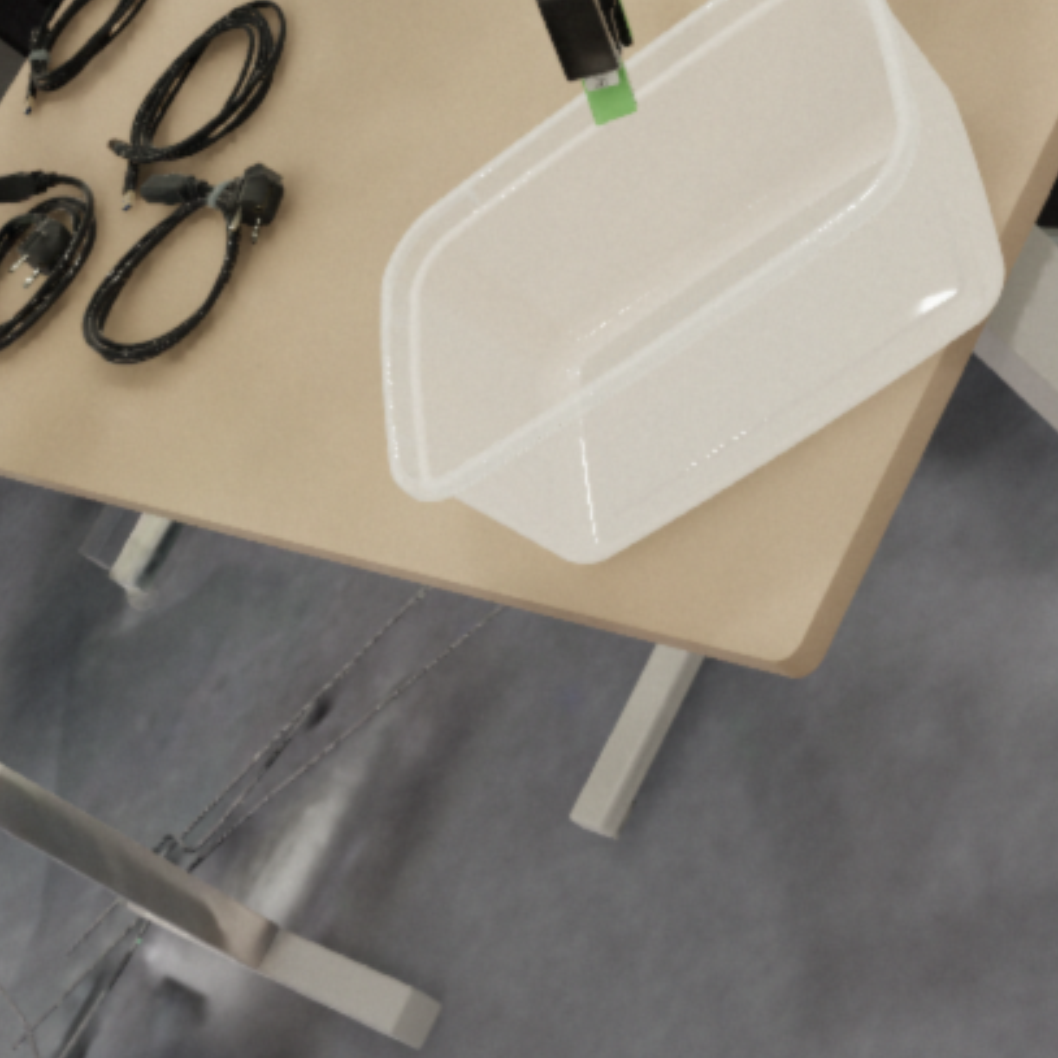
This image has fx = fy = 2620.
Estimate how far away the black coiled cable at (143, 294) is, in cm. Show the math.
True size ≈ 15.3 cm
Endpoints: (101, 356), (220, 182)
Size in pixels = √((220 - 101)² + (356 - 182)²) = 211 px
Depth = focal length × true size / size in pixels = 2620 × 15.3 / 211 = 190.0 cm
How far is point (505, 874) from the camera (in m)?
2.638
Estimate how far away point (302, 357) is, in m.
1.690
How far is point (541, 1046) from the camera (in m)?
2.474
